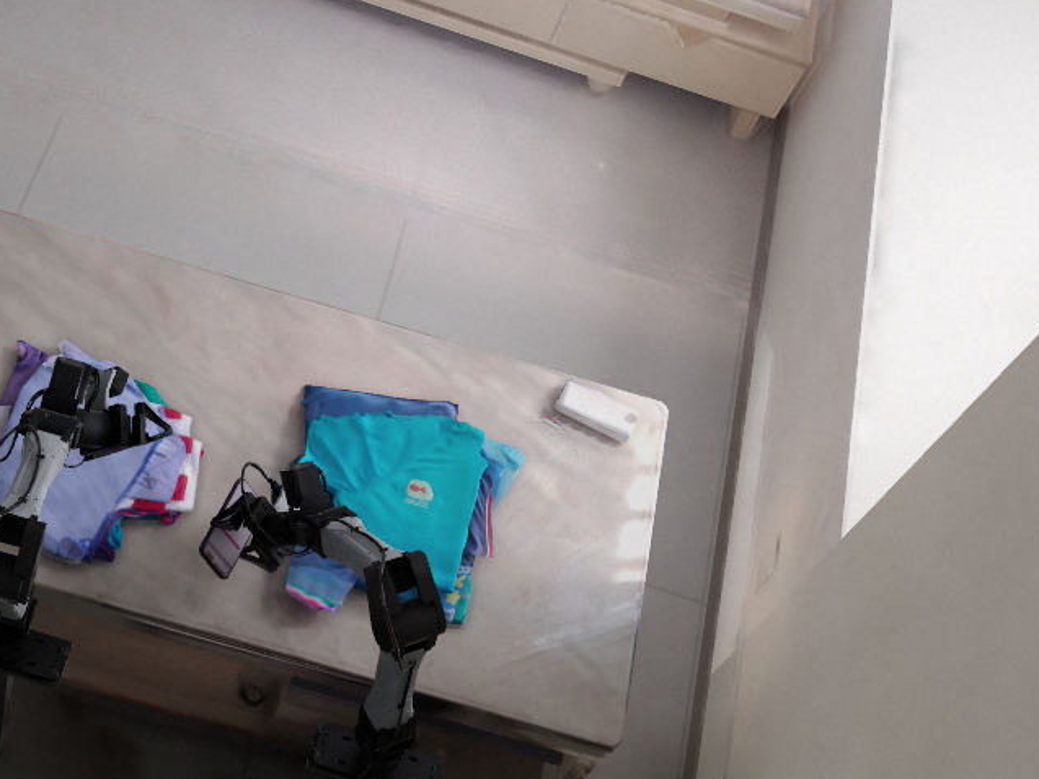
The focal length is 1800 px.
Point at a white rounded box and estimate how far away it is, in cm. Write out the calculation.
Position in the image: (588, 403)
Edges: (561, 392), (632, 428)
Size in pixels = √((632 - 561)² + (428 - 392)²) = 80 px
Physical size ≈ 14.5 cm
Distance = focal length × physical size / size in pixels = 1800 × 14.5 / 80 = 326.2 cm
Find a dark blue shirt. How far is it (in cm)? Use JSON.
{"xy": [362, 404], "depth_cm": 319.5}
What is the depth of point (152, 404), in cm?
310.8
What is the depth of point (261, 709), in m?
3.222
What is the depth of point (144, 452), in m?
3.039
